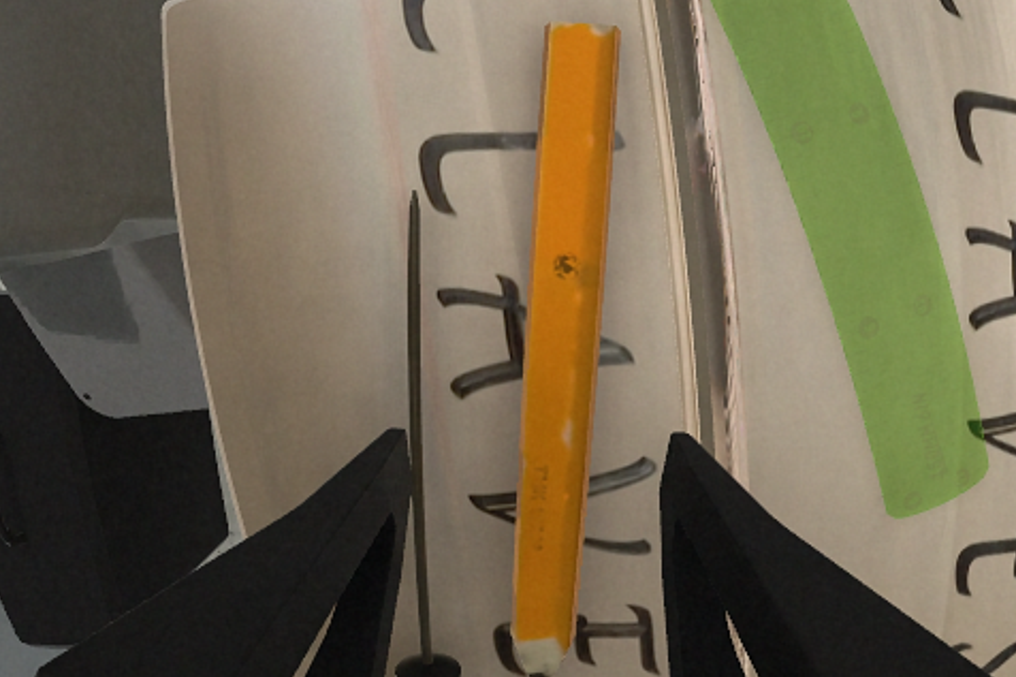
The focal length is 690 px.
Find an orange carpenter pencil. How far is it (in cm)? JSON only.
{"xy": [545, 643], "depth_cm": 17.0}
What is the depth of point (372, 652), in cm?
9.7
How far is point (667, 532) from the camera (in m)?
0.11
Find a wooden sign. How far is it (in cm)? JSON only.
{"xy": [955, 37], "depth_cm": 14.1}
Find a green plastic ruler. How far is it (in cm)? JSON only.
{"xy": [897, 351], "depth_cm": 15.9}
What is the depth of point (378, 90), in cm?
14.8
